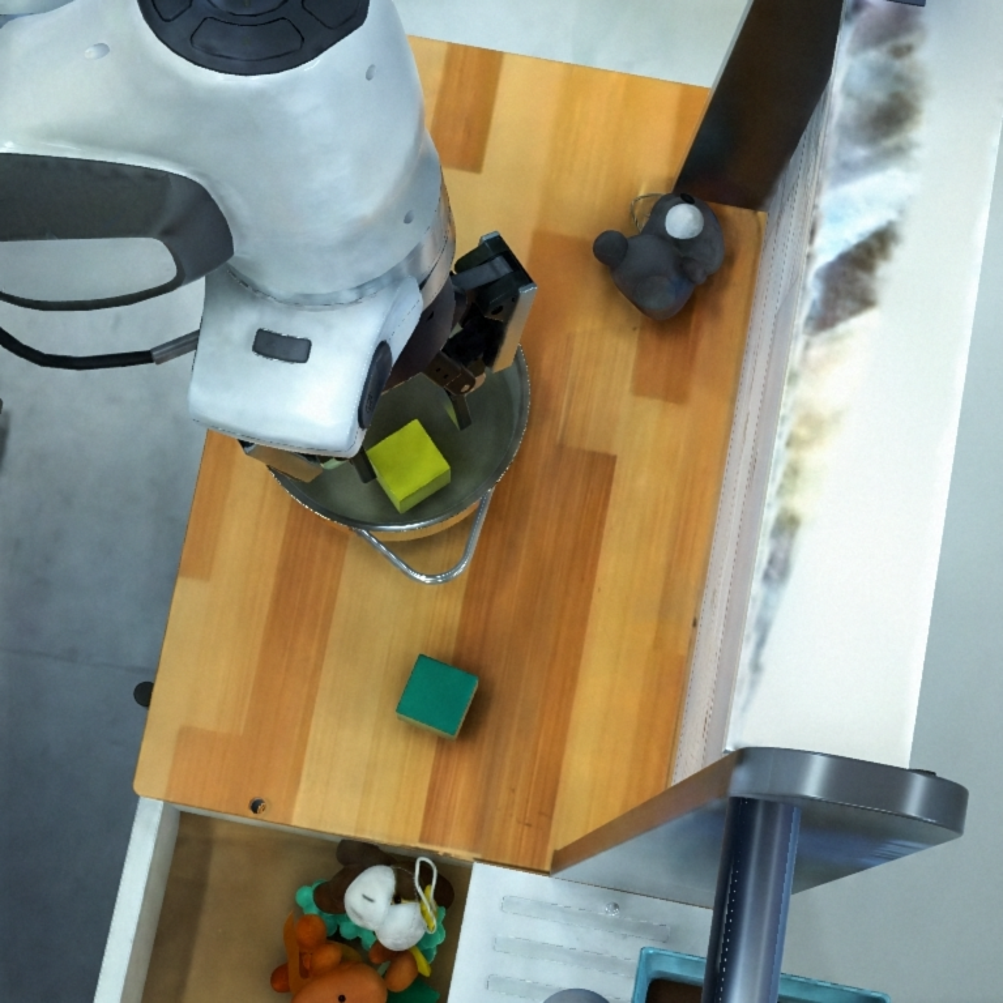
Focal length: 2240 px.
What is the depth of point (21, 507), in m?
1.65
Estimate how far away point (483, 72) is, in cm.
112.0
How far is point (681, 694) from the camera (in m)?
1.05
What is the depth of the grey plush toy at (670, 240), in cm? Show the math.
Actual size ≈ 5.9 cm
Endpoints: (620, 291), (707, 204)
Apparent size = √((707 - 620)² + (291 - 204)²) = 123 px
Depth = focal length · actual size / apparent size = 2240 · 5.9 / 123 = 107.4 cm
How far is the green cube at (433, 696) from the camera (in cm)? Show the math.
Actual size ≈ 3.0 cm
Endpoints: (406, 685), (467, 710)
Apparent size = √((467 - 406)² + (710 - 685)²) = 66 px
Depth = focal length · actual size / apparent size = 2240 · 3.0 / 66 = 101.8 cm
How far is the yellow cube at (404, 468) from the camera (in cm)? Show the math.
Actual size ≈ 3.2 cm
Endpoints: (381, 484), (436, 448)
Apparent size = √((436 - 381)² + (484 - 448)²) = 66 px
Depth = focal length · actual size / apparent size = 2240 · 3.2 / 66 = 108.6 cm
